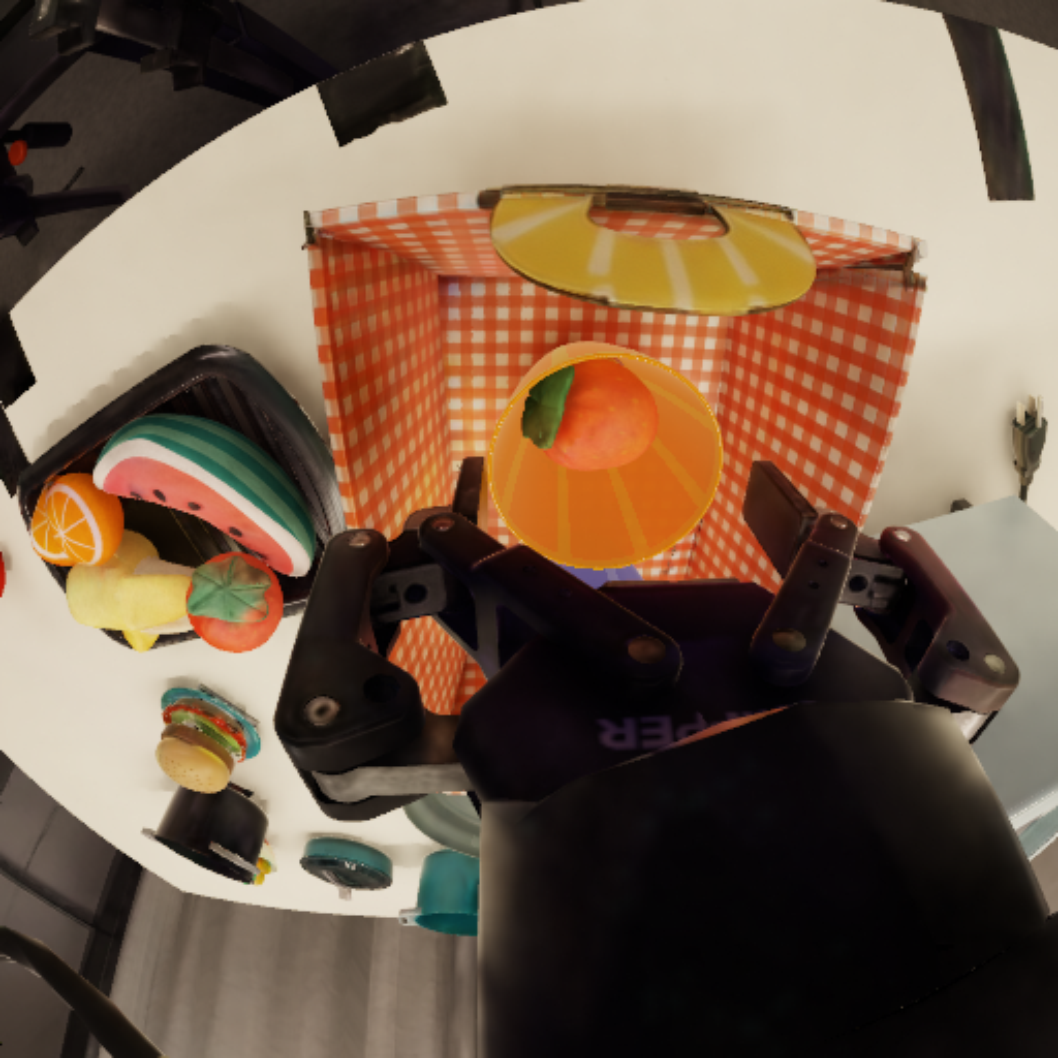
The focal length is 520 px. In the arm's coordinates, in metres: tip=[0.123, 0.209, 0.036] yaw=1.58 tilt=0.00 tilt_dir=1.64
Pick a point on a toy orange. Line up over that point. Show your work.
Toy orange: at (83, 517)
Spot straight below the gripper: (609, 445)
Offset right in the picture ≈ -0.262 m
Offset up in the picture ≈ -0.030 m
Picture right, in the arm's axes = (cos(yaw), sin(yaw)) = (cos(1.58), sin(1.58)) = (-0.009, 1.000)
Picture up, in the arm's axes = (-sin(yaw), cos(yaw)) = (-1.000, -0.009)
Move = offset right × picture right + offset up × picture up = -0.262 × (-0.009, 1.000) + (-0.030) × (-1.000, -0.009) = (0.032, -0.262) m
Goal = tip + move = (0.123, 0.209) + (0.032, -0.262) = (0.155, -0.053) m
Distance to move = √(0.032² + (-0.262)²) = 0.264 m
Lined up to begin with (within 0.02 m)? 0.264 ≥ 0.02, so no
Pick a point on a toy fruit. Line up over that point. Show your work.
Toy fruit: at (589, 395)
Spot straight below the gripper: (609, 445)
Offset right in the picture ≈ -0.008 m
Offset up in the picture ≈ 0.017 m
Picture right, in the arm's axes = (cos(yaw), sin(yaw)) = (cos(1.58), sin(1.58)) = (-0.009, 1.000)
Picture up, in the arm's axes = (-sin(yaw), cos(yaw)) = (-1.000, -0.009)
Move = offset right × picture right + offset up × picture up = -0.008 × (-0.009, 1.000) + 0.017 × (-1.000, -0.009) = (-0.017, -0.008) m
Goal = tip + move = (0.123, 0.209) + (-0.017, -0.008) = (0.106, 0.201) m
Distance to move = √((-0.017)² + (-0.008)²) = 0.019 m
Lined up to begin with (within 0.02 m)? 0.019 < 0.02, so yes
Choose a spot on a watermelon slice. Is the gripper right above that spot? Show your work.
Watermelon slice: at (234, 482)
Spot straight below the gripper: (609, 445)
Offset right in the picture ≈ -0.165 m
Offset up in the picture ≈ -0.022 m
Picture right, in the arm's axes = (cos(yaw), sin(yaw)) = (cos(1.58), sin(1.58)) = (-0.009, 1.000)
Picture up, in the arm's axes = (-sin(yaw), cos(yaw)) = (-1.000, -0.009)
Move = offset right × picture right + offset up × picture up = -0.165 × (-0.009, 1.000) + (-0.022) × (-1.000, -0.009) = (0.023, -0.165) m
Goal = tip + move = (0.123, 0.209) + (0.023, -0.165) = (0.146, 0.044) m
Distance to move = √(0.023² + (-0.165)²) = 0.167 m
Lined up (within 0.02 m)? 0.167 ≥ 0.02, so no
